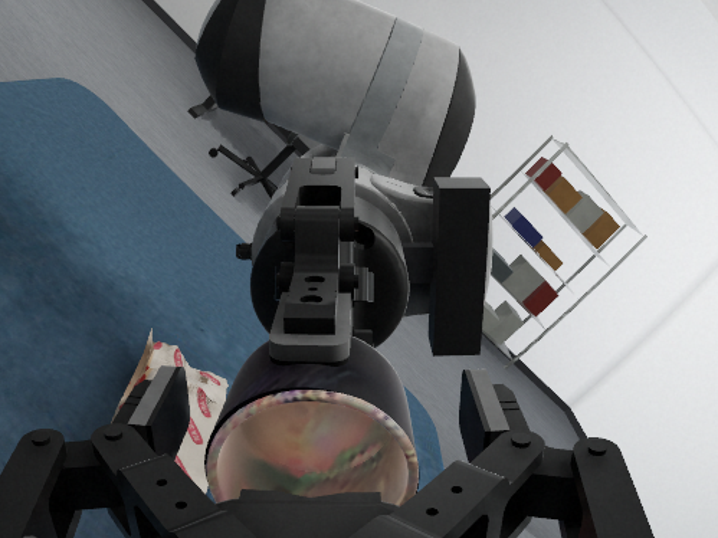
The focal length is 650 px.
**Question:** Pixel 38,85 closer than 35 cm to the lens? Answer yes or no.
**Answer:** no

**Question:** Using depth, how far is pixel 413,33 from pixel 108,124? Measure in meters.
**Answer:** That's roughly 0.532 m.

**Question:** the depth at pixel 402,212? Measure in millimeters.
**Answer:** Estimated at 339 mm.

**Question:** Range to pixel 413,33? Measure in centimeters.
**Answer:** About 37.2 cm.

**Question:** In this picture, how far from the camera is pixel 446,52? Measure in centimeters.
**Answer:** It's about 37.3 cm away.

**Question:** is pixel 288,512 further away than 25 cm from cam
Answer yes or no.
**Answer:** no

